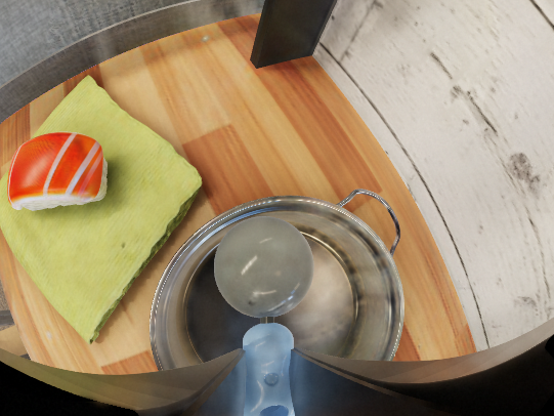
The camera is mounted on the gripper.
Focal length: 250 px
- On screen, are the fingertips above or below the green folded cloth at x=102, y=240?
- Below.
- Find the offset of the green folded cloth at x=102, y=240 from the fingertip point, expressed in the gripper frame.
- Left: 0.071 meters, up: 0.032 meters, forward: 0.027 meters.
